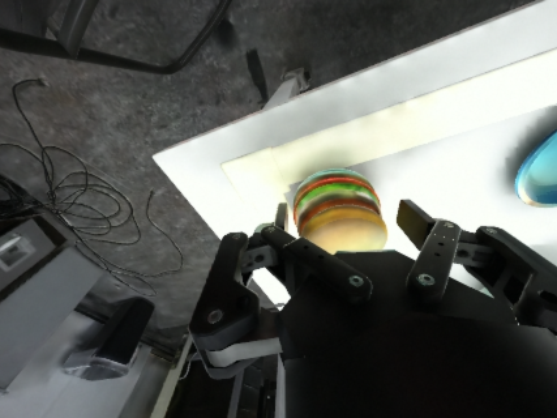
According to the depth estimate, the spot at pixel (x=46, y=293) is 140.3 centimeters from the camera.
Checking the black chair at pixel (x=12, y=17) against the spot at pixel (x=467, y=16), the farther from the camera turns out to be the spot at pixel (x=467, y=16).
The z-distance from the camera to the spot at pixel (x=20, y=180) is 125.2 centimeters.
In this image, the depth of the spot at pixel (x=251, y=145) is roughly 16.9 centimeters.
